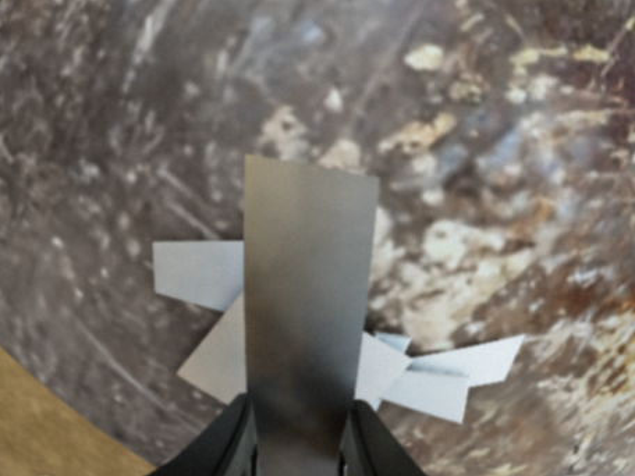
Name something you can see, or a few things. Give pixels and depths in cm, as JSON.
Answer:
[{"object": "offcut", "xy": [222, 284], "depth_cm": 16.5}]

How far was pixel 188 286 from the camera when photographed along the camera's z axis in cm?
16.6

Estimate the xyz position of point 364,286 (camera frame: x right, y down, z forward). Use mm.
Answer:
(9, 9, 76)

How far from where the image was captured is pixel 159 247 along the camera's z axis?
0.160 meters

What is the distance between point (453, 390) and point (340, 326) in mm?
129

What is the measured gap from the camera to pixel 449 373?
7.06 inches

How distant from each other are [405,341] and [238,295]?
0.072 meters

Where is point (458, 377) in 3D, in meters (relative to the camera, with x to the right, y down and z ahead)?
(0.065, 0.065, 0.177)

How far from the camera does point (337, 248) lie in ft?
0.246

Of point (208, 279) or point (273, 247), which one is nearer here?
point (273, 247)

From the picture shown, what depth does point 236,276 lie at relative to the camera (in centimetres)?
16.4

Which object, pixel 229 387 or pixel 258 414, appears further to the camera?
pixel 229 387

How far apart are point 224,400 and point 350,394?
12.1cm

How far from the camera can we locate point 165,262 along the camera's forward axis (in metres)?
0.163

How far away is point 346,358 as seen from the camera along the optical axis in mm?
81

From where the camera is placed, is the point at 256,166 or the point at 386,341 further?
the point at 386,341

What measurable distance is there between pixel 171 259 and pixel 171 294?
16 mm

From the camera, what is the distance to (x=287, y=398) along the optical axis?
8.7 centimetres
